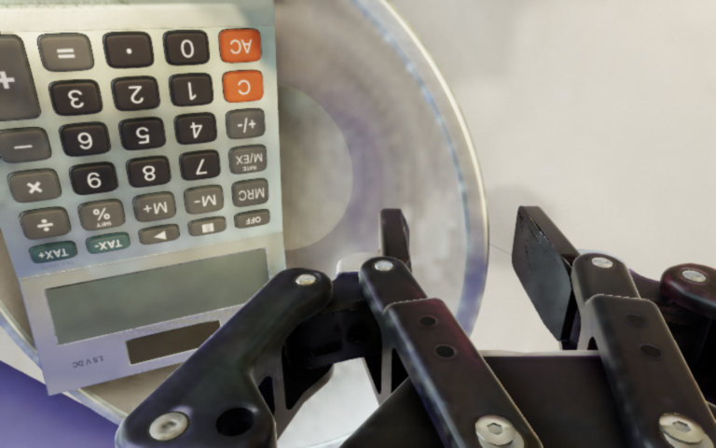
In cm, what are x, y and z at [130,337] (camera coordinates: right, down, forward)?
(-9.1, 4.5, 20.8)

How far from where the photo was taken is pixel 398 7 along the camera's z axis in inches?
7.86

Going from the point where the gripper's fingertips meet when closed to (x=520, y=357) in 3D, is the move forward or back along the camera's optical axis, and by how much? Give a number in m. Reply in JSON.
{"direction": "back", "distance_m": 0.075}

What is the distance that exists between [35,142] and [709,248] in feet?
0.817

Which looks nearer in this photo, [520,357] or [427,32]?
[520,357]

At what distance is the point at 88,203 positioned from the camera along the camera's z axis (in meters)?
0.184

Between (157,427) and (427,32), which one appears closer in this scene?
(157,427)

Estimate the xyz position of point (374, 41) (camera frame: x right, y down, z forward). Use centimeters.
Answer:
(0.5, -5.9, 16.9)

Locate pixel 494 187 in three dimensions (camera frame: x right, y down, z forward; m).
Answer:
(0.057, -0.015, 0.218)

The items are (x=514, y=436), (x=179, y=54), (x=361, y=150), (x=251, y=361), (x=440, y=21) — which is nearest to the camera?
(x=514, y=436)

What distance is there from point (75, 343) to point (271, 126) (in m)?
0.112

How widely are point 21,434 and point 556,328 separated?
1.074 feet

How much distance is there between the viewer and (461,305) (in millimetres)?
156

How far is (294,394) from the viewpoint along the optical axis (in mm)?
116

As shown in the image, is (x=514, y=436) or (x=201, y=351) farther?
(x=201, y=351)

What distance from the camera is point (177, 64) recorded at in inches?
6.86

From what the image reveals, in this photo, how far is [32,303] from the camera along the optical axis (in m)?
0.190

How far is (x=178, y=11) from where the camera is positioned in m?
0.169

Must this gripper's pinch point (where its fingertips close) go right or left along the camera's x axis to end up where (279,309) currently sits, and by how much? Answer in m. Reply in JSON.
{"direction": "left", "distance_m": 0.048}

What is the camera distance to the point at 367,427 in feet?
0.269

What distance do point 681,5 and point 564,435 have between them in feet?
0.548

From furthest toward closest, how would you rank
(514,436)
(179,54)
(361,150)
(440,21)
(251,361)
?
(361,150)
(440,21)
(179,54)
(251,361)
(514,436)

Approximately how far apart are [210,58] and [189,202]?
0.053 m

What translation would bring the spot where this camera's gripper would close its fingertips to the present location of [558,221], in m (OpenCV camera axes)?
(0.051, -0.004, 0.047)

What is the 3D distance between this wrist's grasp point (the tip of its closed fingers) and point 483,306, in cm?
8.2

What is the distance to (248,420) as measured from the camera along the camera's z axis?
8.2cm

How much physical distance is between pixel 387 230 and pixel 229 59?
0.084 m
